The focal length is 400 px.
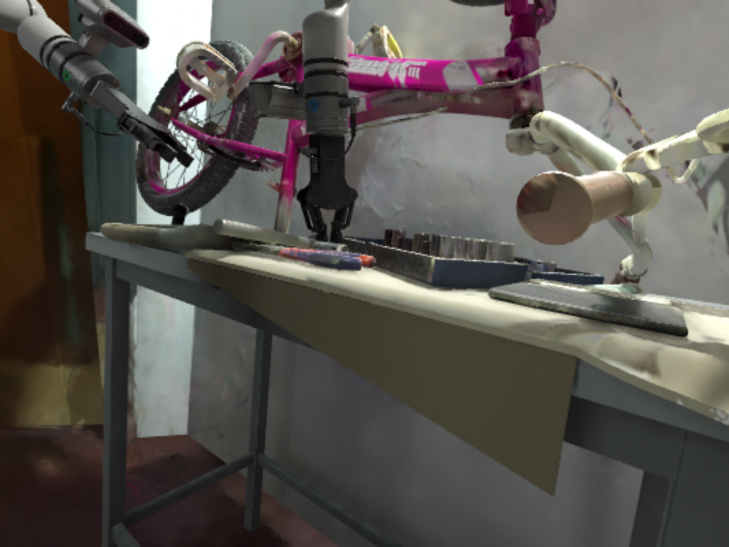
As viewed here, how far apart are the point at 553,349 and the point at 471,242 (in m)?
0.200

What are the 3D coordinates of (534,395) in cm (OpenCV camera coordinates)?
(10.4, 7.6, 25.0)

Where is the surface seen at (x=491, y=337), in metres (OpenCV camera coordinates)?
(0.083, 0.042, 0.263)

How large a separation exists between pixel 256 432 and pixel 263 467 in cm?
8.9

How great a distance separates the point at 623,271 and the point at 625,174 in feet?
1.148

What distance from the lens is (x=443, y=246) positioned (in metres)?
0.473

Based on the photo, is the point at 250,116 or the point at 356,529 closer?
the point at 250,116

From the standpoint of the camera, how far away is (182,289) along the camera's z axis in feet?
1.834

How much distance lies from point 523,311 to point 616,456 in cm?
10.5

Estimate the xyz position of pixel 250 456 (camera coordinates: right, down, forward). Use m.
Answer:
(-0.296, 0.473, 1.023)

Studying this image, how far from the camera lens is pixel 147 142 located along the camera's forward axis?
1.699 ft

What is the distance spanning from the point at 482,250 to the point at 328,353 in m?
0.190

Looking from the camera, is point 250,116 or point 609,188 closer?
point 609,188

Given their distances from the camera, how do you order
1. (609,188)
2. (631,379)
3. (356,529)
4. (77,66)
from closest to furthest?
1. (631,379)
2. (609,188)
3. (77,66)
4. (356,529)

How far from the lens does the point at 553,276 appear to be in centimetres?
39.3

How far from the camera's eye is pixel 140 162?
3.110ft

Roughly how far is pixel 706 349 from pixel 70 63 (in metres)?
0.735

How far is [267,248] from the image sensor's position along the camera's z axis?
46.4cm

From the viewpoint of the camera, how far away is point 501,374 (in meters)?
0.261

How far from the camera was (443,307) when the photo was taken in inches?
11.16

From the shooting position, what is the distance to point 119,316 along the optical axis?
2.307ft

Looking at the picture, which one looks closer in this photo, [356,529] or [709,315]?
[709,315]

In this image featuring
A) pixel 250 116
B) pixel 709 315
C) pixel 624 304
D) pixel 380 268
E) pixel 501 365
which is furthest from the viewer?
pixel 250 116
